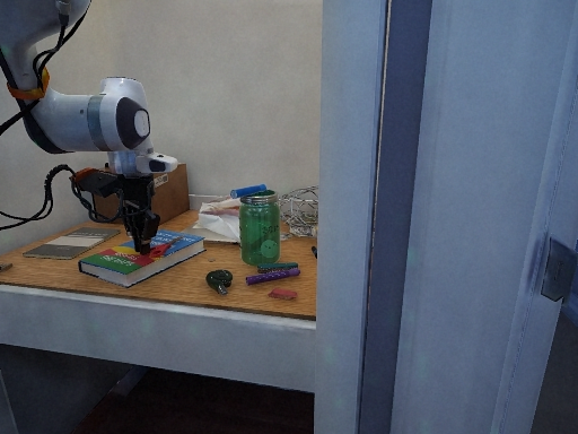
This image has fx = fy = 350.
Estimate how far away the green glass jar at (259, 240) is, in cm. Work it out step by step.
Physical size ≈ 13.6 cm
Edges: (259, 204), (259, 264)
Size in the image = 264 - 204 = 60 px
Distance = focal length * physical size / size in the image = 350 * 13.6 / 60 = 79.3 cm
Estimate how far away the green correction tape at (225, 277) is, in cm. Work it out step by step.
Physical size ≈ 5.6 cm
Edges: (206, 275), (231, 285)
Size in the image = sqrt((231 - 206)^2 + (285 - 275)^2) = 27 px
Distance = focal length * physical size / size in the image = 350 * 5.6 / 27 = 72.6 cm
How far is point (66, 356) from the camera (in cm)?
110.0
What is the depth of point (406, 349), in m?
0.449
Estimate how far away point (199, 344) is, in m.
0.667
